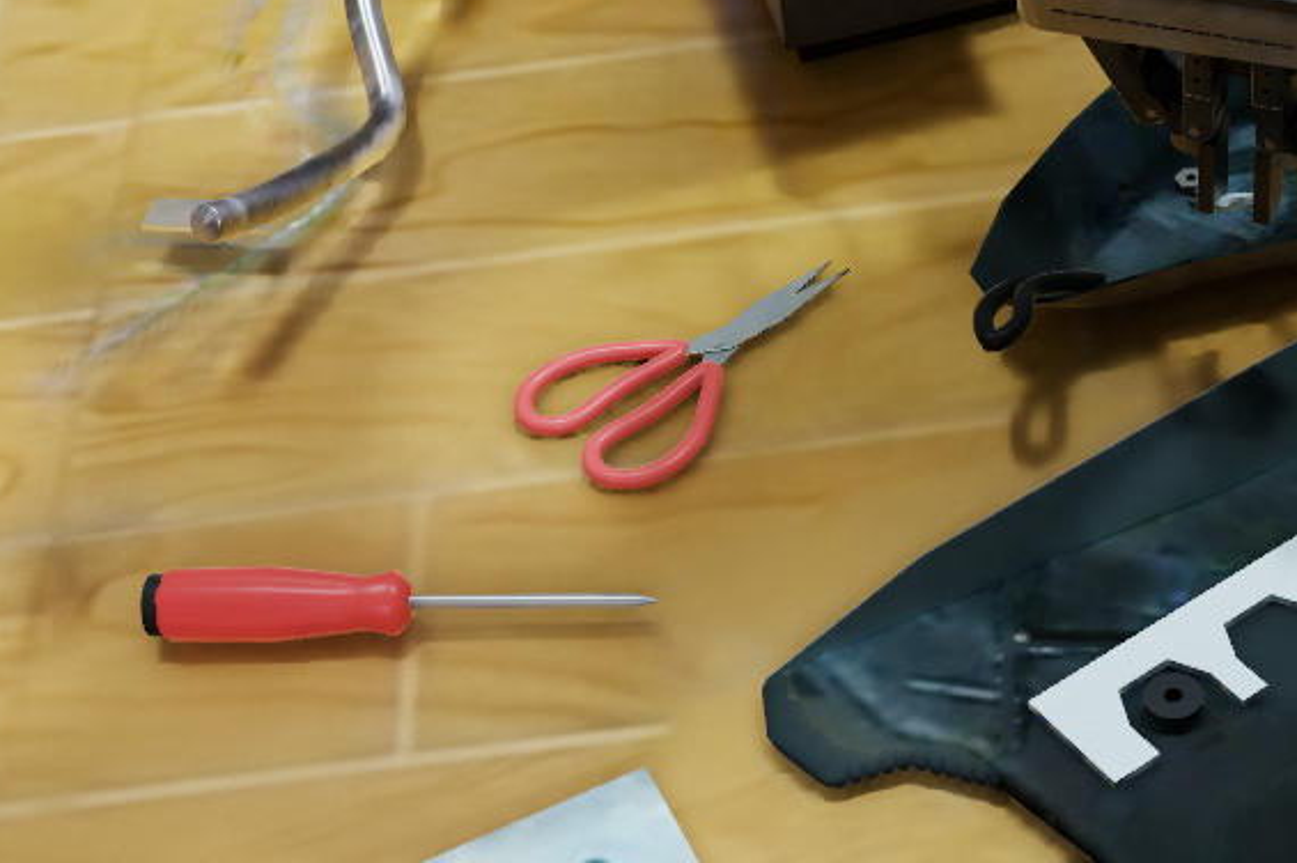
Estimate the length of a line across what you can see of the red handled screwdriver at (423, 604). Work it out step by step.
Physical size ≈ 20.3 cm
Edges: (140, 604), (647, 604)
Size in the image = 647 - 140 = 507 px
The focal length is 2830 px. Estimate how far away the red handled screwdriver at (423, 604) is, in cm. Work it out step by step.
Distance = focal length · physical size / size in the image = 2830 · 20.3 / 507 = 113.3 cm
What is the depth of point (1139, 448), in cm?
113.1
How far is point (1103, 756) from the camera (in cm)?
100.8
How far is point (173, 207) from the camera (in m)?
1.32
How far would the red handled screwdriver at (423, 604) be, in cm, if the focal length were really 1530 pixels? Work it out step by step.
Distance = focal length · physical size / size in the image = 1530 · 20.3 / 507 = 61.3 cm
